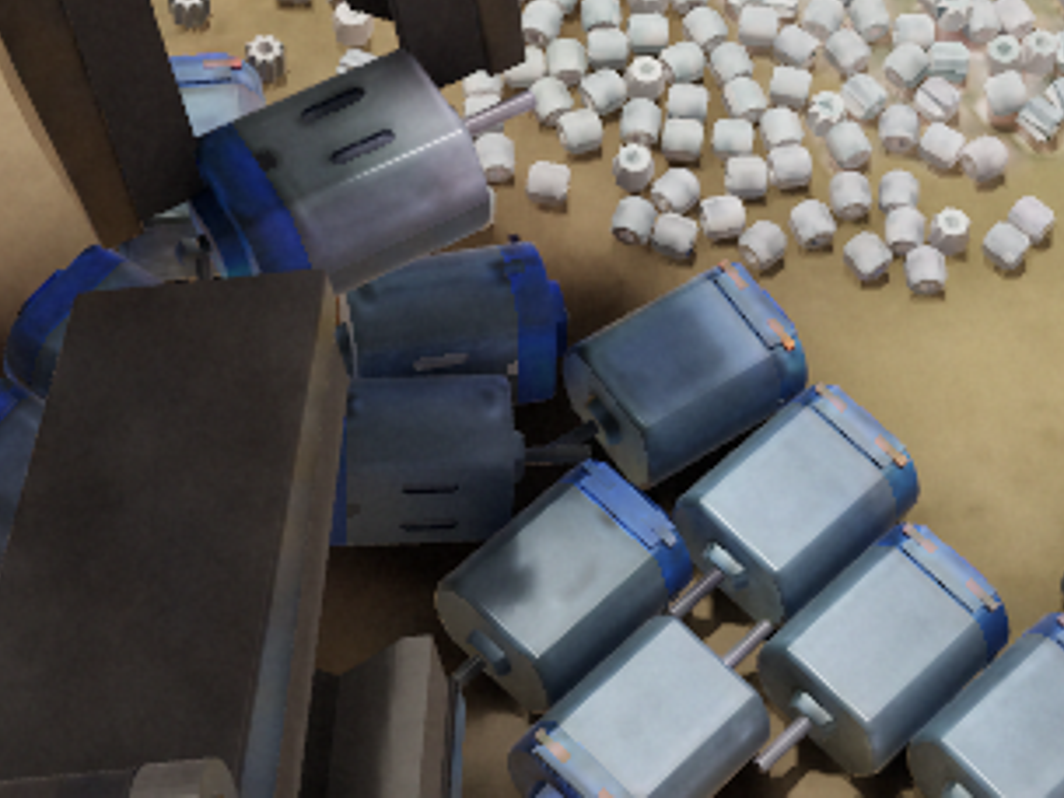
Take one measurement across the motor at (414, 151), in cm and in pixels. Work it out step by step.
Actual size: about 3.7 cm
Opposite edges: (196, 246), (535, 99)
Size in the image = sqrt((535 - 196)^2 + (246 - 99)^2) = 369 px
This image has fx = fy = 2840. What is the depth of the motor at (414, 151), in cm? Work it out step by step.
Distance from the camera = focal length * actual size / size in the image = 2840 * 3.7 / 369 = 28.5 cm
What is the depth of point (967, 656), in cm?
33.0
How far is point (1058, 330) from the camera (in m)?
0.37
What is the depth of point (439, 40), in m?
0.28
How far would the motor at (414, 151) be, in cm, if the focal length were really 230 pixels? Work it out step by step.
Distance from the camera = focal length * actual size / size in the image = 230 * 3.7 / 369 = 2.3 cm
